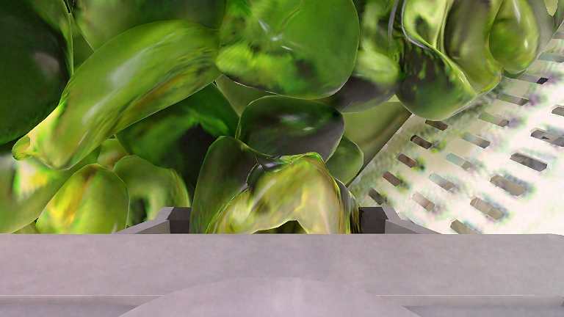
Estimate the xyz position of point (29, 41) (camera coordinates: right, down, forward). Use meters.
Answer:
(-0.110, -0.051, 0.199)

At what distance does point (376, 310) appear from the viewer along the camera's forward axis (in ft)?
0.22

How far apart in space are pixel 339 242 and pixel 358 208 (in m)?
0.06

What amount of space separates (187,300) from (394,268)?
0.07 m

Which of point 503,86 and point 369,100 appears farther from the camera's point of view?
point 503,86

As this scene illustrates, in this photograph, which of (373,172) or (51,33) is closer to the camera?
(51,33)

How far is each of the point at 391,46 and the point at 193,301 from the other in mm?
184

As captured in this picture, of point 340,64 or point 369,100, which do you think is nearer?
point 340,64

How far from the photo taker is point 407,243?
0.14 meters

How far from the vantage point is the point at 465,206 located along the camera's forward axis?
249 mm

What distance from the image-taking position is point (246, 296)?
2.56 inches

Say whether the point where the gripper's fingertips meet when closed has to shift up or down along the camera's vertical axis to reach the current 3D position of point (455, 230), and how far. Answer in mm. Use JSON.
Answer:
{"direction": "down", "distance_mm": 33}

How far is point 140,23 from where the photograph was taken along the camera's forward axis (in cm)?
18.6

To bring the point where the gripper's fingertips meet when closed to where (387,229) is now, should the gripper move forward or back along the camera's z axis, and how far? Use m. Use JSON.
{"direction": "back", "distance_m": 0.021}

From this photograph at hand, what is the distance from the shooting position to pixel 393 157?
1.080ft

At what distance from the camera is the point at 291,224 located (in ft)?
0.59

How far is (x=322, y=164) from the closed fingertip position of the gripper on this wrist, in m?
0.05

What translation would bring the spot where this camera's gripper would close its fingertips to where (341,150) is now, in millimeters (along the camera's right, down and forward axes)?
(38, -33, 81)

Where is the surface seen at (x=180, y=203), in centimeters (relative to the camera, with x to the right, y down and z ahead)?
(-5.0, 2.2, 22.7)

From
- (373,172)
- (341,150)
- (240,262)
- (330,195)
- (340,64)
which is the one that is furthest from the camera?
(373,172)

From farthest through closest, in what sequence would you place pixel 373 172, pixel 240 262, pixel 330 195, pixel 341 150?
pixel 373 172 > pixel 341 150 > pixel 330 195 > pixel 240 262

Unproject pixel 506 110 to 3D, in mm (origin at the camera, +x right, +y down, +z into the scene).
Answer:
(133, -28, 271)

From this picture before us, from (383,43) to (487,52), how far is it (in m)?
0.07

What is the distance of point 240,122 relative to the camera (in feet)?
0.76

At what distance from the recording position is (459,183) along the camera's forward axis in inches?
10.39

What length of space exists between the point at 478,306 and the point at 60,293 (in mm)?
103
